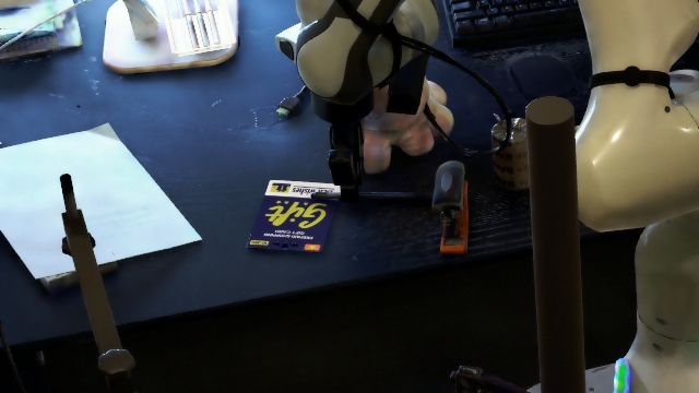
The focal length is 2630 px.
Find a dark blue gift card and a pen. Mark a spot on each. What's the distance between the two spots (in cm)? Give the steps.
Dark blue gift card: at (303, 228), depth ≈ 316.2 cm
Pen: at (369, 197), depth ≈ 319.2 cm
Difference across the image ≈ 8.9 cm
Depth difference = 319.2 - 316.2 = 3.0 cm
Total distance = √(difference across the image² + depth difference²) = √(8.9² + 3.0²) = 9.4 cm
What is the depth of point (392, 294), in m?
4.19
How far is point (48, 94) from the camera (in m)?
3.44
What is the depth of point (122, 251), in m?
3.13
